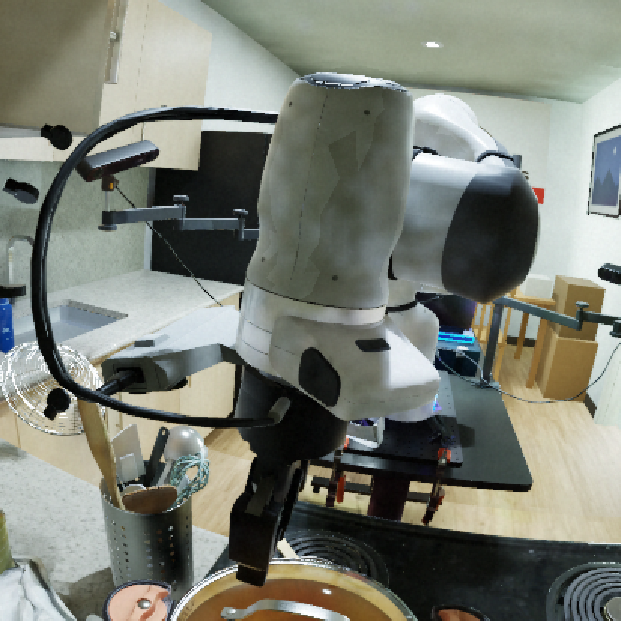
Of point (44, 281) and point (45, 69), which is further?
point (45, 69)

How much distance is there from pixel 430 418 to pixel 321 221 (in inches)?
36.64

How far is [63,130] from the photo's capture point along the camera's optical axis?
15.5 centimetres

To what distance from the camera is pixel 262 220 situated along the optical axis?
0.27 meters

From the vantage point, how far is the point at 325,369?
0.764 feet

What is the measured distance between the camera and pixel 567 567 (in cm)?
61.2

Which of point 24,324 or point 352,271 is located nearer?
point 352,271

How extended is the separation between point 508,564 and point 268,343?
0.63 metres

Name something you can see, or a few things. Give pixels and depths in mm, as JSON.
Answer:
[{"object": "wooden spatula", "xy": [102, 453], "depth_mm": 528}]

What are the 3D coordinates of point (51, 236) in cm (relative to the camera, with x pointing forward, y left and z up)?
(187.6, 113.6, 30.1)

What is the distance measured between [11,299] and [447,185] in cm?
182.9

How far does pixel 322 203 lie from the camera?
238 millimetres

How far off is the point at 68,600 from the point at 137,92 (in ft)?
6.08

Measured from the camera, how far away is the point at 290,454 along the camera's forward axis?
28.3 centimetres

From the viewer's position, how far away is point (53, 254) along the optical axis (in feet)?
6.26

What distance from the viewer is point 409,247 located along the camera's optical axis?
31.1 cm

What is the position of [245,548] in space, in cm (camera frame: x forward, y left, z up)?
(27.3, 3.9, -14.9)

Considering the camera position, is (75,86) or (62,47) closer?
(62,47)
